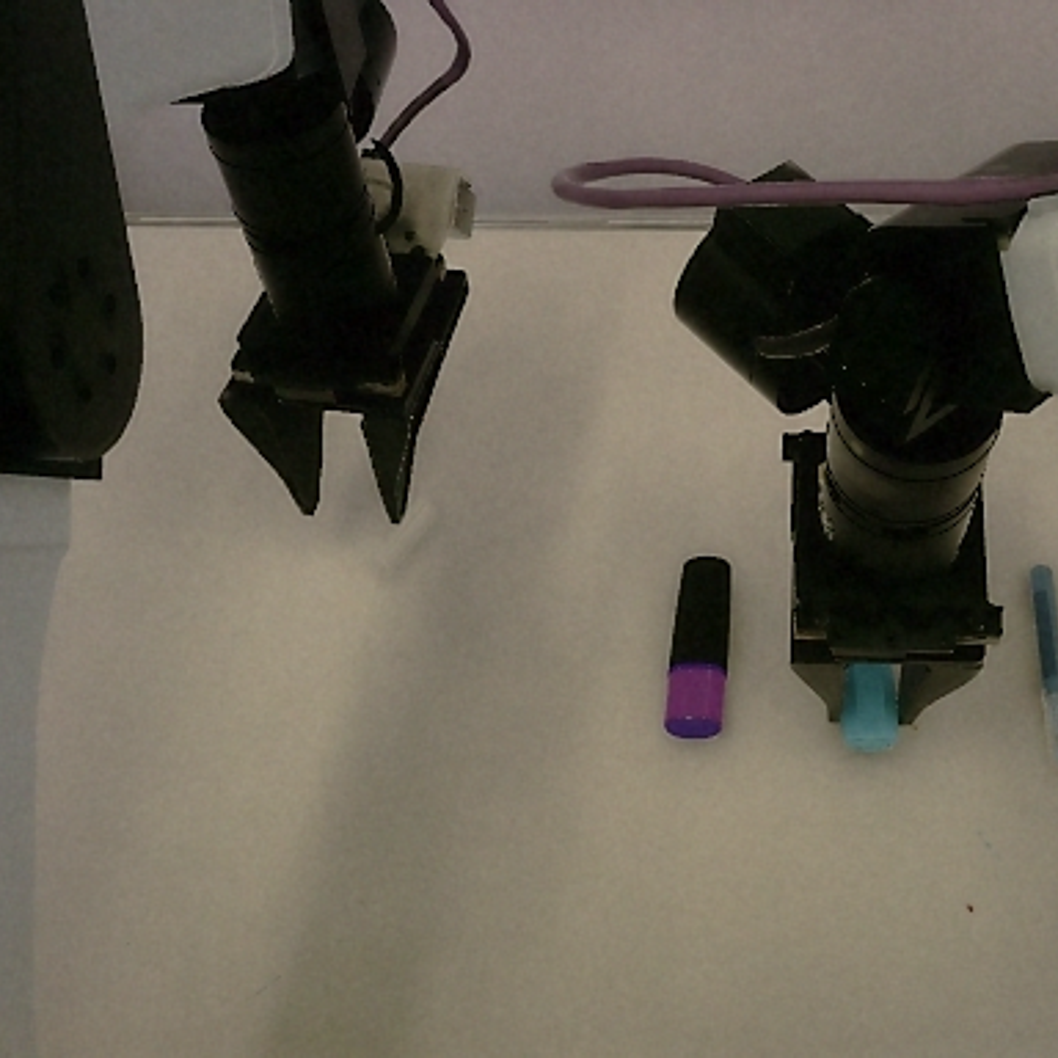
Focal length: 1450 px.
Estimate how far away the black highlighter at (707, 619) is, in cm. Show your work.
Real span ≈ 2.6 cm
Endpoints: (675, 616), (729, 622)
Apparent span = √((729 − 675)² + (622 − 616)²) = 54 px
Distance = focal length × real span ÷ apparent span = 1450 × 2.6 ÷ 54 = 69.8 cm
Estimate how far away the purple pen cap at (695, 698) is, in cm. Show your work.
Real span ≈ 3.3 cm
Endpoints: (692, 737), (698, 667)
Apparent span = √((698 − 692)² + (737 − 667)²) = 70 px
Distance = focal length × real span ÷ apparent span = 1450 × 3.3 ÷ 70 = 68.4 cm
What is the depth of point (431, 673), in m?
0.688
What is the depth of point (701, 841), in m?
0.615
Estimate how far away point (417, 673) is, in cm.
68.8
